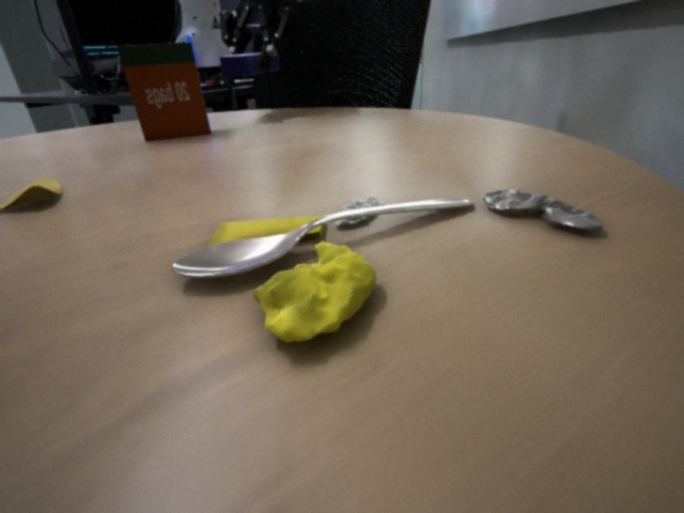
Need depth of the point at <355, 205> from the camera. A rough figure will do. 10 in.
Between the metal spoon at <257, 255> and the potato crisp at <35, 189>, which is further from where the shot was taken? The potato crisp is the more distant one.
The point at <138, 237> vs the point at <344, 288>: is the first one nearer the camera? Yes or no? no
